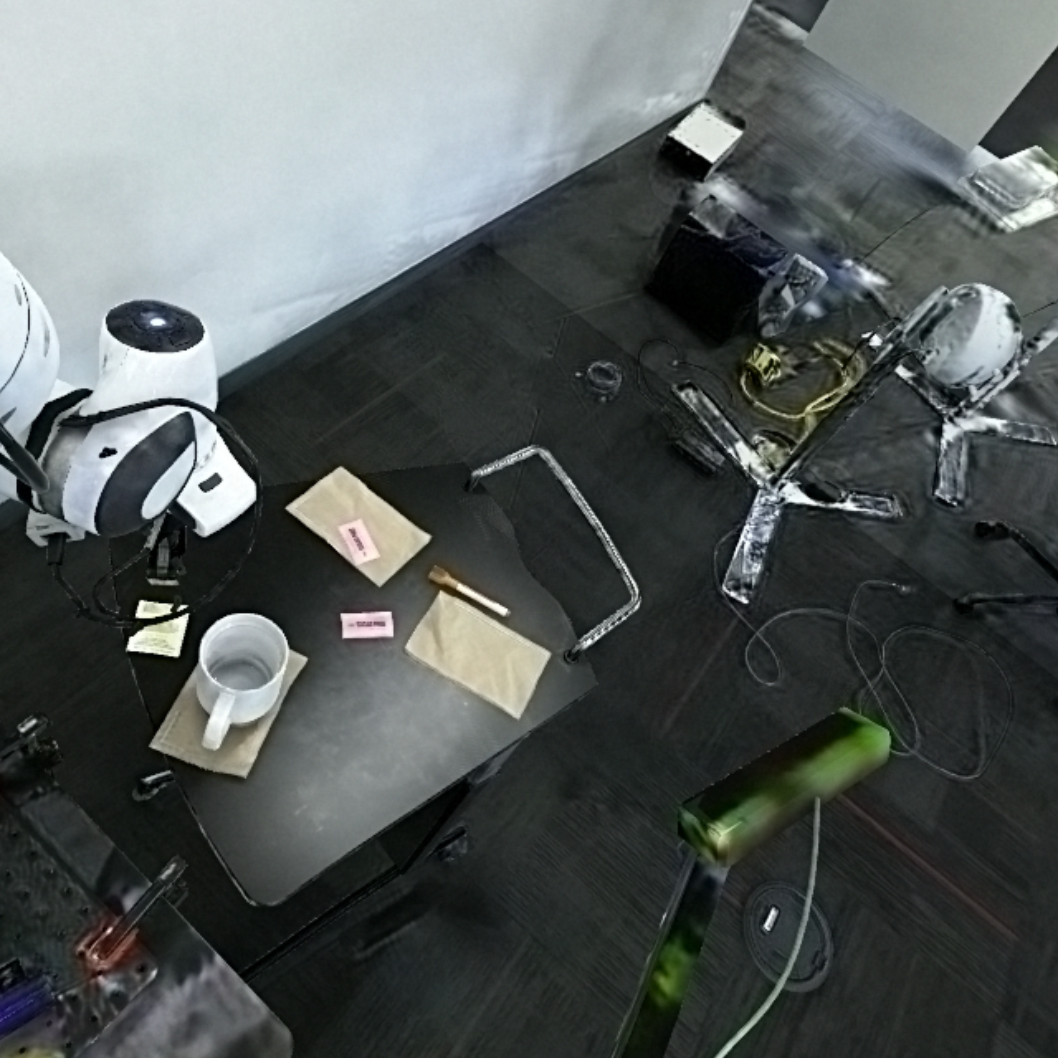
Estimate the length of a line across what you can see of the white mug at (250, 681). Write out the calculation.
Real size ~ 8.6 cm
Edges: (197, 681), (280, 681)
Size in the image = 280 - 197 = 83 px
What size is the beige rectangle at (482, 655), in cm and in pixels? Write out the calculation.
Real size ~ 16.5 cm
Edges: (421, 620), (535, 686)
Size in the image = sqrt((535 - 421)**2 + (686 - 620)**2) = 132 px
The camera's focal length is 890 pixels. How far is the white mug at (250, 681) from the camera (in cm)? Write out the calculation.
Distance = focal length * real size / size in the image = 890 * 8.6 / 83 = 92.2 cm
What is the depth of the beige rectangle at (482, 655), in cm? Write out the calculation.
Distance = focal length * real size / size in the image = 890 * 16.5 / 132 = 111.2 cm
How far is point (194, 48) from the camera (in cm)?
156.6
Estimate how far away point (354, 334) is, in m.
2.766
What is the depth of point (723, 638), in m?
2.522
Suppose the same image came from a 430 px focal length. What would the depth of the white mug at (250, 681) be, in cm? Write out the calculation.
Distance = focal length * real size / size in the image = 430 * 8.6 / 83 = 44.6 cm
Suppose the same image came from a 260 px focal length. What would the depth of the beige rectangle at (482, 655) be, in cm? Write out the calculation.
Distance = focal length * real size / size in the image = 260 * 16.5 / 132 = 32.5 cm
